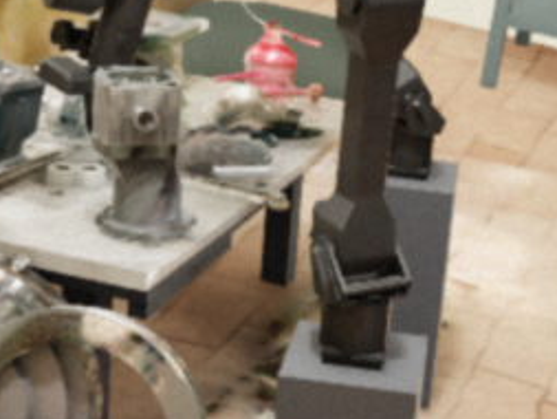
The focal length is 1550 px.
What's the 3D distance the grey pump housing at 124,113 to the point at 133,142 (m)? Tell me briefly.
About 0.04 m.
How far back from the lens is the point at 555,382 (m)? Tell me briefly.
Looks like 2.36 m.
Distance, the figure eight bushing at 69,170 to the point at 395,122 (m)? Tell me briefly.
~0.46 m
